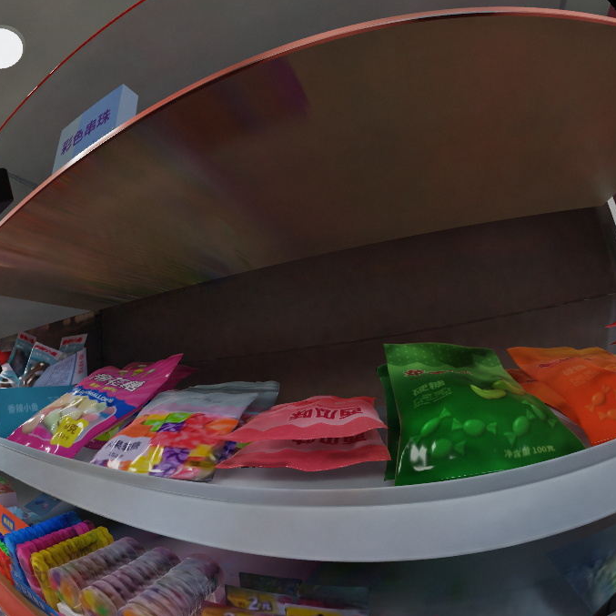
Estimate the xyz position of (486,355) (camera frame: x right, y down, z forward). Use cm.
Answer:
(18.6, 4.6, 30.5)

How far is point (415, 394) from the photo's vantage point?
0.23m

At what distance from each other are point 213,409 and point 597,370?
1.183 feet

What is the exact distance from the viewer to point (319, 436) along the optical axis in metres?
0.21

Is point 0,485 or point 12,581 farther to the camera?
point 0,485

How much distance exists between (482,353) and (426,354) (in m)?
0.07

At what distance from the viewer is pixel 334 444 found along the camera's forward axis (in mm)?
249

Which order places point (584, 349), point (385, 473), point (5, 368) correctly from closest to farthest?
point (385, 473) < point (584, 349) < point (5, 368)

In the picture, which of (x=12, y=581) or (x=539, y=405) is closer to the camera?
(x=539, y=405)

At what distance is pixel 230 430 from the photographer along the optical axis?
292 millimetres

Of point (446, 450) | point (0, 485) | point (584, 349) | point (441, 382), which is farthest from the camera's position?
point (0, 485)

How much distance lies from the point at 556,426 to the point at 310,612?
294 millimetres

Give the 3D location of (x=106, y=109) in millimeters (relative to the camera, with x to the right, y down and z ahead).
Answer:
(-246, -263, 314)

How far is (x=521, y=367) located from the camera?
282 mm

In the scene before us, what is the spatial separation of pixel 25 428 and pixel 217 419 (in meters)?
0.26

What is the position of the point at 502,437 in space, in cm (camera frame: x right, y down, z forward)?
(11.5, 7.1, 15.8)

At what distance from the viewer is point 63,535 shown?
1.058 ft

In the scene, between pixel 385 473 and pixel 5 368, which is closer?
pixel 385 473

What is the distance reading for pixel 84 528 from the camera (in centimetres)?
36.4

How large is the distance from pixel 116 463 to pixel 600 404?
1.255ft

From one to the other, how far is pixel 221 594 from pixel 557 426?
0.47 m

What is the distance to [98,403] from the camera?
0.33 metres

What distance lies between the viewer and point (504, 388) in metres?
0.20
